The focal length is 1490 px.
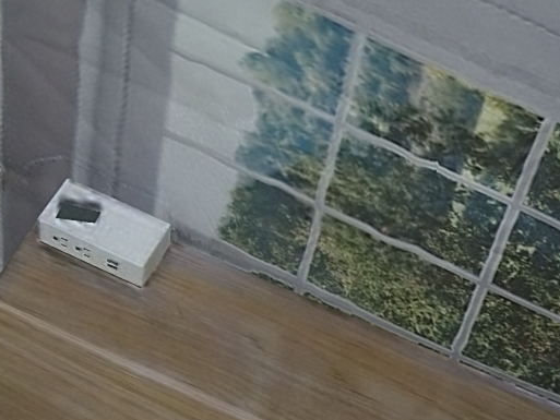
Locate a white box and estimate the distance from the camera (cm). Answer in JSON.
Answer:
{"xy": [134, 255], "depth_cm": 171.2}

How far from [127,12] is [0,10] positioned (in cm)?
17.3

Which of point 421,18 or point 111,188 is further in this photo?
point 111,188

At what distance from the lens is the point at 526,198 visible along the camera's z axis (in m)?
1.509

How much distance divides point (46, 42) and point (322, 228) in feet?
1.231

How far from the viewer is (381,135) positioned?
154.4 cm

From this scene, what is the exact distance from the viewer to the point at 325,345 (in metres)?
1.722

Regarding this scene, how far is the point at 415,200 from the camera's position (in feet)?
5.192

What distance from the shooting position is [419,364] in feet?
5.639

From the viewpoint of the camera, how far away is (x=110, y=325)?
5.615ft

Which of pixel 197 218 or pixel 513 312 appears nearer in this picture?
pixel 513 312

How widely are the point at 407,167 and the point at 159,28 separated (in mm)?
303

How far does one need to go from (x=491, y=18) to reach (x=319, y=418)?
528 millimetres

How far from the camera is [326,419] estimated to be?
65.67 inches

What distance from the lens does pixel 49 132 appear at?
1787mm

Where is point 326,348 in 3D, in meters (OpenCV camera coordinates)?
(0.054, 0.159, 1.720)

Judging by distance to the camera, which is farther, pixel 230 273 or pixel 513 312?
pixel 230 273

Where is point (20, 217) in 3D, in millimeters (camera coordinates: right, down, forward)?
(-334, 10, 1928)
